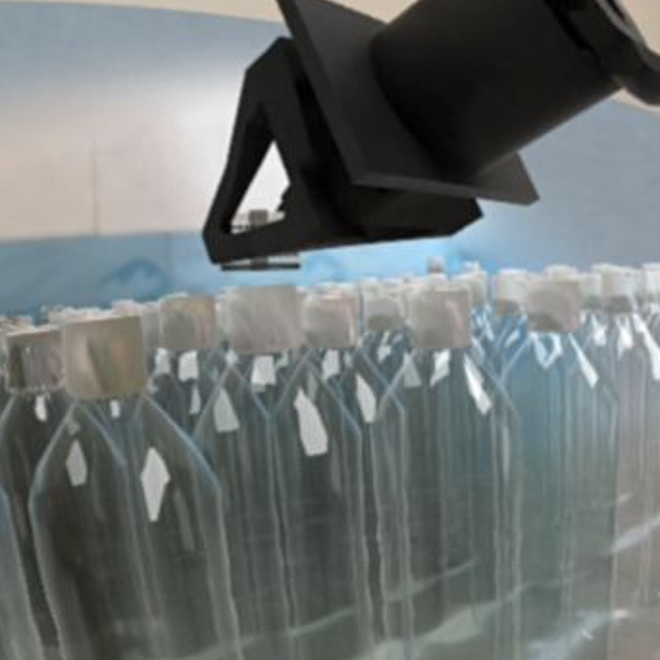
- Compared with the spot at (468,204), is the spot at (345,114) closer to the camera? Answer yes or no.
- Yes
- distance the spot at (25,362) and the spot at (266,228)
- 12.6 centimeters
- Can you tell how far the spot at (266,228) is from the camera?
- 21.9 centimeters
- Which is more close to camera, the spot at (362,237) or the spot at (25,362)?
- The spot at (362,237)
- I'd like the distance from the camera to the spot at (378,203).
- 19.1 centimeters
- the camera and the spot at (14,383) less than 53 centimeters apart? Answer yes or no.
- Yes
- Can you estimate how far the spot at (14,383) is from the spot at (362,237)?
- 16.6 centimeters
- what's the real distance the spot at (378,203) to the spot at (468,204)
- 5.4 centimeters
